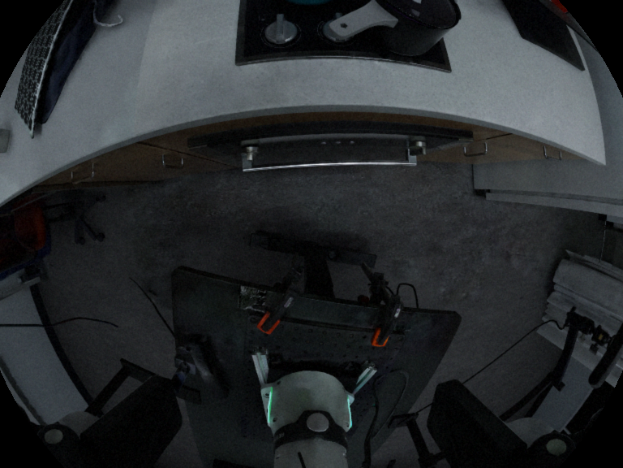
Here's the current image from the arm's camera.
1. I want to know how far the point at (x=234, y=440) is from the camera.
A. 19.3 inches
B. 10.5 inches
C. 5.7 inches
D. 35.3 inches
A
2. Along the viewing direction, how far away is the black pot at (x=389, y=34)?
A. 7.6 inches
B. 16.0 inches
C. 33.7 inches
A
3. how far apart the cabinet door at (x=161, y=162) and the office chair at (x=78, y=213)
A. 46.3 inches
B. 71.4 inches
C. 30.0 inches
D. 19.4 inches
A
